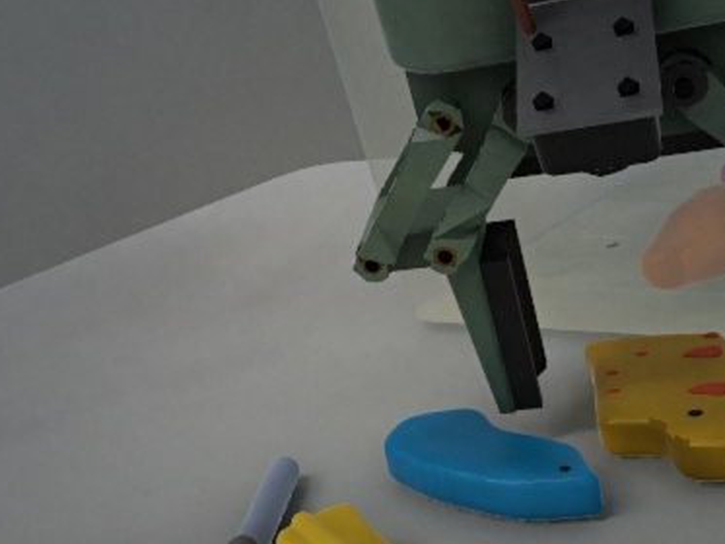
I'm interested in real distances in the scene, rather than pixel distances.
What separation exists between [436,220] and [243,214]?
44.5 centimetres

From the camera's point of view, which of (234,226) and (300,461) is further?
(234,226)

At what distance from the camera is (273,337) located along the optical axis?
45.5 centimetres

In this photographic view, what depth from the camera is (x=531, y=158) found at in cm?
26.2

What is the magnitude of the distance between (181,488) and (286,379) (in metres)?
0.081

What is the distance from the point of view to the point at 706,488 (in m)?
0.269

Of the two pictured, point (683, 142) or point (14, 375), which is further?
point (14, 375)

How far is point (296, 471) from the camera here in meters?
0.313

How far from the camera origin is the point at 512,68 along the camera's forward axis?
25.1cm

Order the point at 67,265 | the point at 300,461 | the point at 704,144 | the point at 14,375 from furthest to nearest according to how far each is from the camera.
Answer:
the point at 67,265, the point at 14,375, the point at 300,461, the point at 704,144

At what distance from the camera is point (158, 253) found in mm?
659

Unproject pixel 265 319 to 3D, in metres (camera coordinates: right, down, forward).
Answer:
(-0.043, 0.021, 0.481)

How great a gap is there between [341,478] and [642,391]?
0.088 metres

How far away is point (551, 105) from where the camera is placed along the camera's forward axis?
0.211 m

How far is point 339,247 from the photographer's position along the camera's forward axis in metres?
0.576

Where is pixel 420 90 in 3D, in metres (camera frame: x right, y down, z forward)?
(0.014, -0.043, 0.258)

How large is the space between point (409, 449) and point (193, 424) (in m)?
0.111
